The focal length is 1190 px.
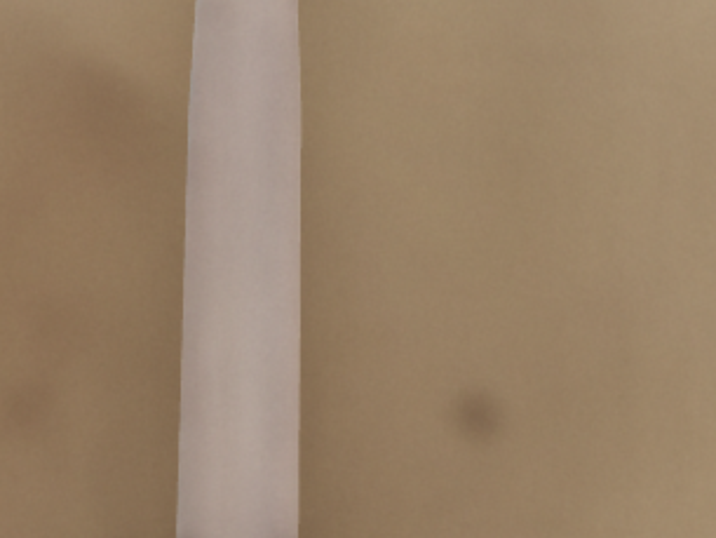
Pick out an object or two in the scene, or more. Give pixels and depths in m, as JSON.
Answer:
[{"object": "white pen", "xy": [264, 360], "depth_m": 0.103}]

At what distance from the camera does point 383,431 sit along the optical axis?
16.0 cm

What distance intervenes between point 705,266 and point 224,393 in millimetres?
87

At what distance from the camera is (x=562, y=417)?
0.161 meters

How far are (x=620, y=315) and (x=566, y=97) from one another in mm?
32

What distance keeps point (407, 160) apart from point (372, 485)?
0.146 feet

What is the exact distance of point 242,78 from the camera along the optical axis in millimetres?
106

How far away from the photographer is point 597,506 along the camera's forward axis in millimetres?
159

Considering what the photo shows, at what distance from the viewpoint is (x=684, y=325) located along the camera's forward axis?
0.535ft

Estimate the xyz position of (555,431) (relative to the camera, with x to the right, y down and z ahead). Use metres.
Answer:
(0.026, 0.021, 0.161)

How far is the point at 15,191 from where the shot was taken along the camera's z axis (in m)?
0.164

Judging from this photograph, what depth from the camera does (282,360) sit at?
0.104m

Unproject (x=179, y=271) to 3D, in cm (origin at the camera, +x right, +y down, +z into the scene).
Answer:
(-2.5, 0.0, 16.3)

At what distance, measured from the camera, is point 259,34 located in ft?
0.353
